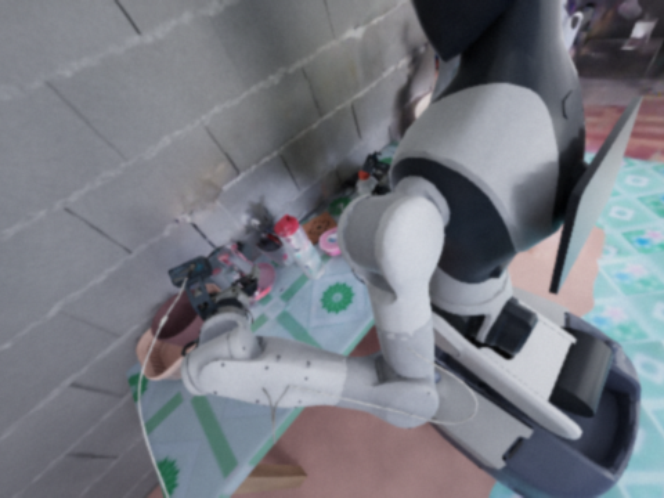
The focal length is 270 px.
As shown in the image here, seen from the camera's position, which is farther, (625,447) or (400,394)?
(625,447)

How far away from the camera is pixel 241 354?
42.1 cm

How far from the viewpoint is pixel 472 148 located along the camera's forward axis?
30.9 centimetres

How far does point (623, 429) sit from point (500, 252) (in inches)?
32.18

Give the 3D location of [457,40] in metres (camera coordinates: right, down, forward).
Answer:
(0.154, -0.254, 0.311)

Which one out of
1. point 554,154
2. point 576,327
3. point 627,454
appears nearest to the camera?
point 554,154

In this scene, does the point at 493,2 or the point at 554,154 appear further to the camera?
the point at 554,154

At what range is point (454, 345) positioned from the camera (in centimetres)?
68.8

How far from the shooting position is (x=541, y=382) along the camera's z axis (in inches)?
24.65

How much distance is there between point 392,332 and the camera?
1.271 ft

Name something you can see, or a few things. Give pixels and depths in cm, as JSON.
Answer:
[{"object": "red-lidded container", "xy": [310, 255], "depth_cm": 90.1}]

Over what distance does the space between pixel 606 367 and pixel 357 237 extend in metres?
0.81

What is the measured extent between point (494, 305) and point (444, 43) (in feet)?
1.79

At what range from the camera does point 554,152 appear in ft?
1.01

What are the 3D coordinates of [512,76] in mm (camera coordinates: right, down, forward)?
(210, -200, 289)

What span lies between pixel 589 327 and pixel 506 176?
2.948 feet

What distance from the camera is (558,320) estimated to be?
2.779ft

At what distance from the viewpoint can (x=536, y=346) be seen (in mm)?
662
